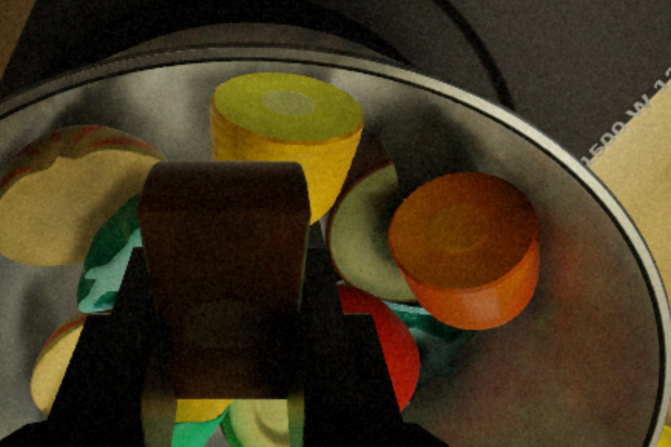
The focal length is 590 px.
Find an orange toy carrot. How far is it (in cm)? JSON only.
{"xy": [466, 253], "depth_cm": 14.4}
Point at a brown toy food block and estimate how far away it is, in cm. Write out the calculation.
Location: (207, 319)
Opposite edges: (149, 279), (303, 279)
Size in pixels = 303 - 149 = 154 px
Real size ≈ 2.2 cm
Distance = focal length · real size / size in pixels = 590 · 2.2 / 154 = 8.4 cm
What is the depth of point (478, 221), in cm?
14.7
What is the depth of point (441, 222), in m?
0.151
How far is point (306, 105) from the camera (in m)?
0.155
